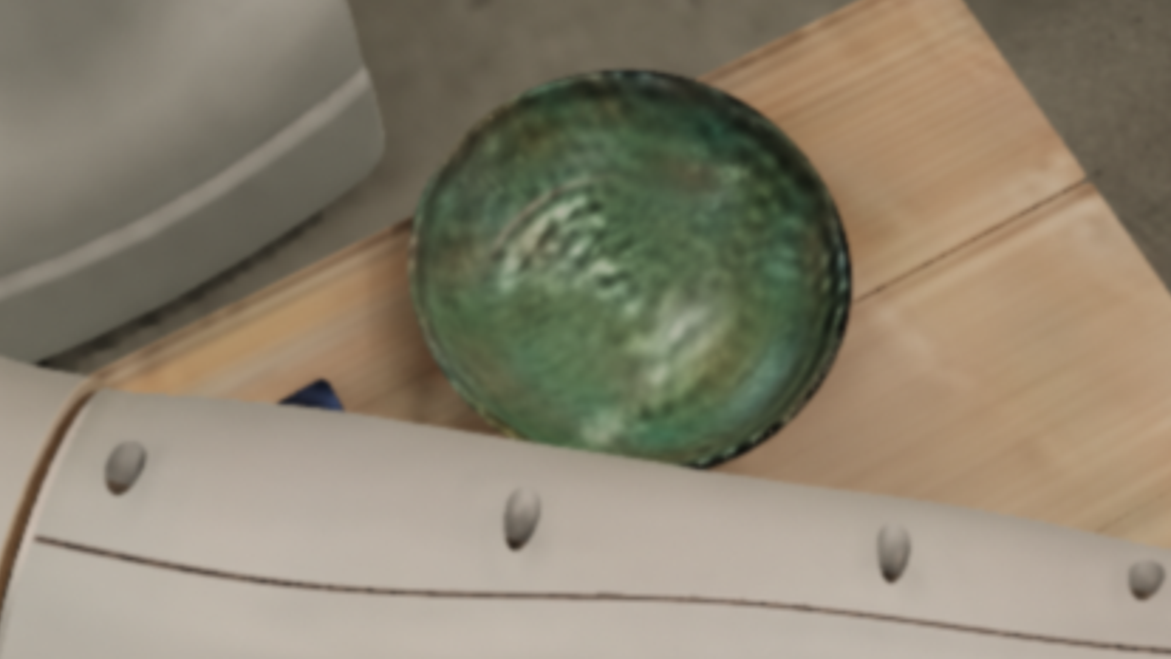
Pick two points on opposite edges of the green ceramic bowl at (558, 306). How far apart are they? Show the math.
Real size ~ 20.6 cm
Edge pixels: (410, 227), (851, 298)
Size in pixels = sqrt((851 - 410)**2 + (298 - 227)**2) = 447 px
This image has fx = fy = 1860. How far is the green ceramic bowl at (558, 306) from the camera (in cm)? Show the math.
Distance from the camera = focal length * real size / size in pixels = 1860 * 20.6 / 447 = 85.7 cm
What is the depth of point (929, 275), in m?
0.917
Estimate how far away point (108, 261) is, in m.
1.200
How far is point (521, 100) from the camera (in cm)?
88.2
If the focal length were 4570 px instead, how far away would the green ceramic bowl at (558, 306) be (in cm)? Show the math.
Distance from the camera = focal length * real size / size in pixels = 4570 * 20.6 / 447 = 210.6 cm
